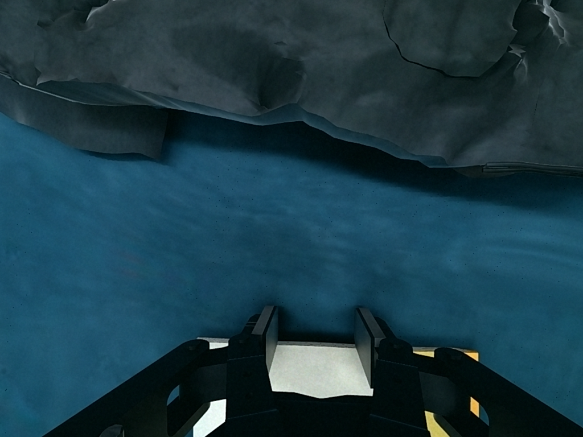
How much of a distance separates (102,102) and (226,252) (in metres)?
0.096

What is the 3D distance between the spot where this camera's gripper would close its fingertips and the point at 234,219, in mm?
76

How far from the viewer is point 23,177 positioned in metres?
0.159

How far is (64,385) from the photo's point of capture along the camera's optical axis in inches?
6.41

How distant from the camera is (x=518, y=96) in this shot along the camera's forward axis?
0.088 metres

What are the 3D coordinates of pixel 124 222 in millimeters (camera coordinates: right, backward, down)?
(-101, -155, 2)

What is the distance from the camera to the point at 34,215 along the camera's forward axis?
0.524ft

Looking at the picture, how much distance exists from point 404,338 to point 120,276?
0.562 ft

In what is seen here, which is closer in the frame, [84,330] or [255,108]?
[255,108]

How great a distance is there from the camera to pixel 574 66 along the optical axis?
0.090 meters

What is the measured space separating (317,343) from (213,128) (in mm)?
137

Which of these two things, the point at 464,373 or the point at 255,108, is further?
the point at 255,108

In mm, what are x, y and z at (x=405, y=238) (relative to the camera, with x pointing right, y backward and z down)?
(63, -142, 11)

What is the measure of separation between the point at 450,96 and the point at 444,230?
7.6 cm

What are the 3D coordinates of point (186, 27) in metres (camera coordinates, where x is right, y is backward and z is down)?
(-0.039, -0.094, -0.071)

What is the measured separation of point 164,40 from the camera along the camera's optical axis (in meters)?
0.097

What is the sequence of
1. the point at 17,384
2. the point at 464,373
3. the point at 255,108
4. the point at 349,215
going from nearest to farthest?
the point at 464,373, the point at 255,108, the point at 349,215, the point at 17,384

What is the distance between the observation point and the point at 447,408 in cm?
8.9

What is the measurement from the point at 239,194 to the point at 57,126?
0.113 metres

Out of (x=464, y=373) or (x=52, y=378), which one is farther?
(x=52, y=378)

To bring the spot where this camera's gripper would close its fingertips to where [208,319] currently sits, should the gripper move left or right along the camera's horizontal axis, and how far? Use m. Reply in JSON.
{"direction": "left", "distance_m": 0.063}

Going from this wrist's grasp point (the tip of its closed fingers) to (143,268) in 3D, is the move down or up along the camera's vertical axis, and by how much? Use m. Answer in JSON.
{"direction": "up", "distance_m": 0.030}

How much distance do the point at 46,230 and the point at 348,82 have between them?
0.194 m

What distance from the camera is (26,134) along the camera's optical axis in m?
0.158

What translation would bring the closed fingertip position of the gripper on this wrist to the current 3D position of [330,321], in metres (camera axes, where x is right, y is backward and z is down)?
(0.009, -0.005, -0.001)

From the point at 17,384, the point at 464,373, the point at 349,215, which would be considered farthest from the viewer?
the point at 17,384

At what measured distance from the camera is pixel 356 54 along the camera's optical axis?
83mm
